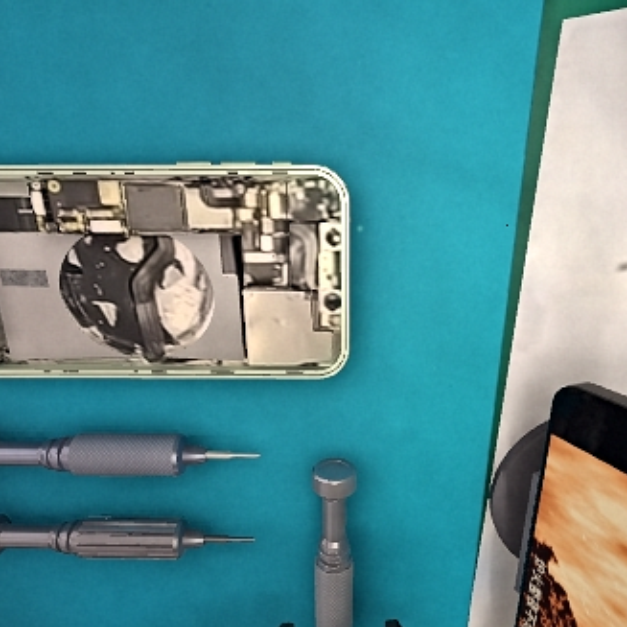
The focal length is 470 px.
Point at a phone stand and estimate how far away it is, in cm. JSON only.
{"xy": [520, 464], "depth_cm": 18.4}
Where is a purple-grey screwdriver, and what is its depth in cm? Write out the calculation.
Pixel: (127, 451)
Edge pixels: (103, 433), (103, 475)
Size in the image = 475 - 433 = 42 px
True size: about 1.5 cm
Distance = focal length * true size / size in the image = 470 * 1.5 / 42 = 16.8 cm
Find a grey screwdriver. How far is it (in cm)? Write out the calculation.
Pixel: (116, 532)
Edge pixels: (109, 517), (109, 557)
Size in the image = 557 - 517 = 40 px
True size: about 1.5 cm
Distance = focal length * true size / size in the image = 470 * 1.5 / 40 = 17.6 cm
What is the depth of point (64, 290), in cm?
16.6
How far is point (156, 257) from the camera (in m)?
0.161
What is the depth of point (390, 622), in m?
0.171
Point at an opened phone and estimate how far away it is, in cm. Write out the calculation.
Pixel: (240, 265)
Edge pixels: (118, 164), (118, 377)
Size in the image = 377 - 164 = 213 px
True size: about 7.1 cm
Distance = focal length * true size / size in the image = 470 * 7.1 / 213 = 15.7 cm
